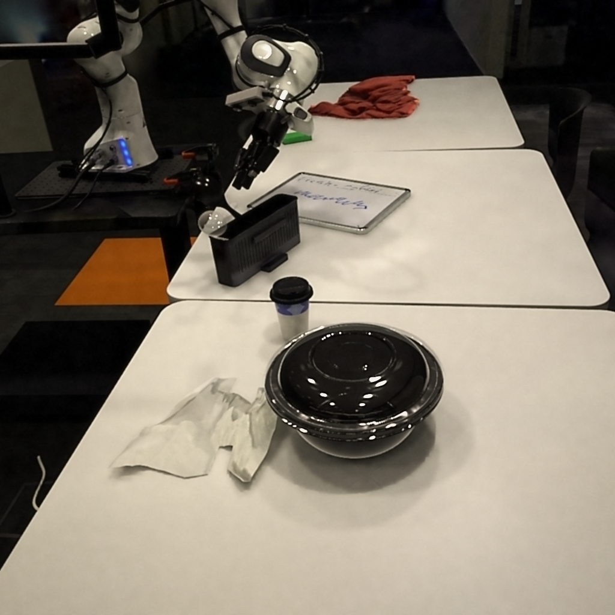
1. Give me the direct distance from the black lidded container seen at 386,445 to the lidded black bowl seen at 351,399. Report lengths in feet. Answer in JSON.
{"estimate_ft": 0.3}
2. the depth at the crumpled whitish sheet seen at 176,445? Report lengths in feet. Answer in JSON.
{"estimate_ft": 3.3}
3. Okay, how far behind the lidded black bowl seen at 351,399 does the spot at 471,263 sit? Report lengths in feet. Answer in JSON.
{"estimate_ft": 1.8}
4. Give the range difference of the red cloth seen at 389,90 relative to the spot at 253,324. Report lengths in feet. Answer in JSON.
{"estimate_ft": 4.5}
5. Out of the black lidded container seen at 386,445 and the whiteboard seen at 364,212, which one is the farther away? Answer in JSON.
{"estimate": "whiteboard"}
6. I'd like the distance from the camera to the spot at 242,511. Report lengths in feet. Answer in JSON.
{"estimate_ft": 3.0}
